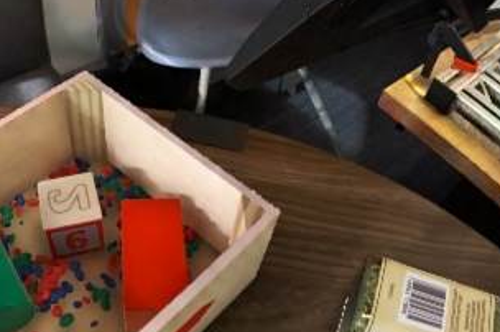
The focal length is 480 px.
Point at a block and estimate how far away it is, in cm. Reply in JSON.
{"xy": [73, 199], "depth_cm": 23.4}
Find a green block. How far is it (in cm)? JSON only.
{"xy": [4, 313], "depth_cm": 19.6}
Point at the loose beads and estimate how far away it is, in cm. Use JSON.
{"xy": [50, 283], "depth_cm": 23.0}
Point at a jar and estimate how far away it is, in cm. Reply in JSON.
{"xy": [374, 316], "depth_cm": 19.2}
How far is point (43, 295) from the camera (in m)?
0.23
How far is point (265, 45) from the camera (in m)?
0.13
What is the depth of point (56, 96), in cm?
24.9
